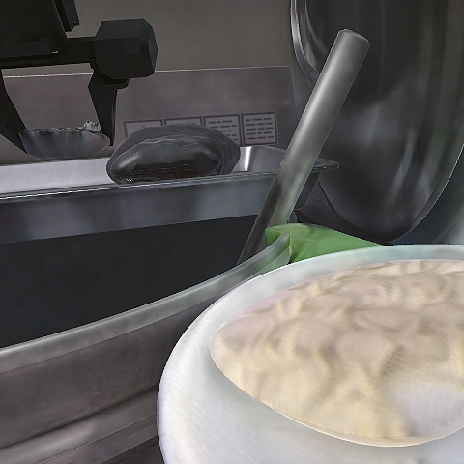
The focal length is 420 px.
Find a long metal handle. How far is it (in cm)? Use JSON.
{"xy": [340, 77], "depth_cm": 31.0}
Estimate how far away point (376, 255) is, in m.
0.305
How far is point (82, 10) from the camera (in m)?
0.694
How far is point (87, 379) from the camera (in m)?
0.204
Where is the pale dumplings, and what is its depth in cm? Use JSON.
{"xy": [347, 375], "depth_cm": 16.7}
